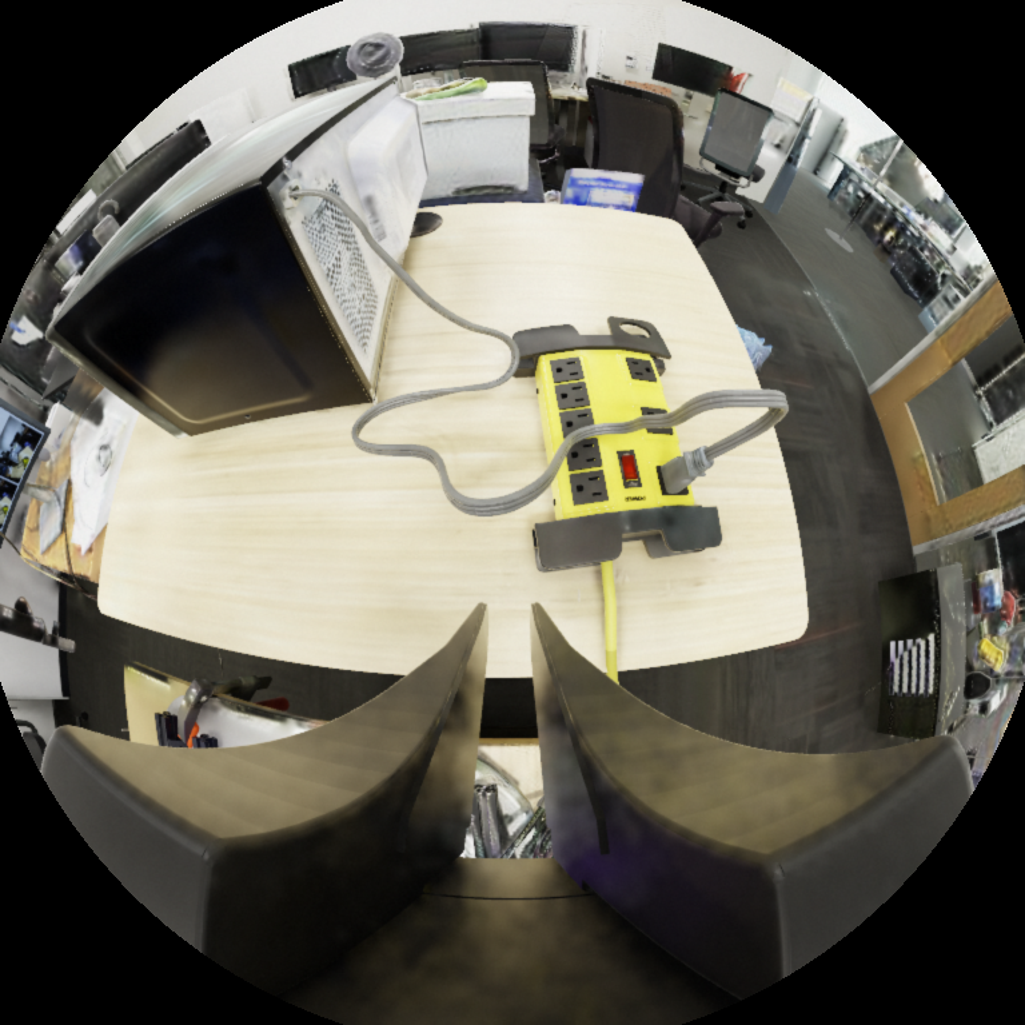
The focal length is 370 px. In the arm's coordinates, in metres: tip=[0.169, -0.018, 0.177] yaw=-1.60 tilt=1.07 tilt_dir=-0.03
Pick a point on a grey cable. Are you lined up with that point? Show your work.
Grey cable: pixel (501, 506)
Where the gripper would land if it went straight down: (510, 614)
Gap right in the image ≈ -0.004 m
Gap up in the image ≈ 0.050 m
Image right, in the arm's axes = (cos(yaw), sin(yaw)) = (cos(-1.60), sin(-1.60)) = (-0.029, -1.000)
Image up, in the arm's axes = (-sin(yaw), cos(yaw)) = (1.000, -0.029)
Move = gap right × image right + gap up × image up = -0.004 × (-0.029, -1.000) + 0.050 × (1.000, -0.029) = (0.050, 0.003) m
Goal = tip + move = (0.169, -0.018) + (0.050, 0.003) = (0.219, -0.015) m
Distance to move = √(0.050² + 0.003²) = 0.050 m
Lined up (within 0.02 m)? 0.050 ≥ 0.02, so no
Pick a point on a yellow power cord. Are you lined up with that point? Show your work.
Yellow power cord: pixel (611, 647)
Where the gripper would land if it went straight down: (510, 614)
Gap right in the image ≈ 0.082 m
Gap up in the image ≈ -0.030 m
Image right, in the arm's axes = (cos(yaw), sin(yaw)) = (cos(-1.60), sin(-1.60)) = (-0.029, -1.000)
Image up, in the arm's axes = (-sin(yaw), cos(yaw)) = (1.000, -0.029)
Move = gap right × image right + gap up × image up = 0.082 × (-0.029, -1.000) + (-0.030) × (1.000, -0.029) = (-0.032, -0.081) m
Goal = tip + move = (0.169, -0.018) + (-0.032, -0.081) = (0.137, -0.099) m
Distance to move = √((-0.032)² + (-0.081)²) = 0.087 m
Lined up (within 0.02 m)? 0.087 ≥ 0.02, so no
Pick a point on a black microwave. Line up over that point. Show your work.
Black microwave: pixel (220, 304)
Where the gripper would land if it went straight down: (510, 614)
Gap right in the image ≈ -0.207 m
Gap up in the image ≈ 0.187 m
Image right, in the arm's axes = (cos(yaw), sin(yaw)) = (cos(-1.60), sin(-1.60)) = (-0.029, -1.000)
Image up, in the arm's axes = (-sin(yaw), cos(yaw)) = (1.000, -0.029)
Move = gap right × image right + gap up × image up = -0.207 × (-0.029, -1.000) + 0.187 × (1.000, -0.029) = (0.193, 0.202) m
Goal = tip + move = (0.169, -0.018) + (0.193, 0.202) = (0.362, 0.184) m
Distance to move = √(0.193² + 0.202²) = 0.279 m
Lined up before the move (within 0.02 m)? 0.279 ≥ 0.02, so no
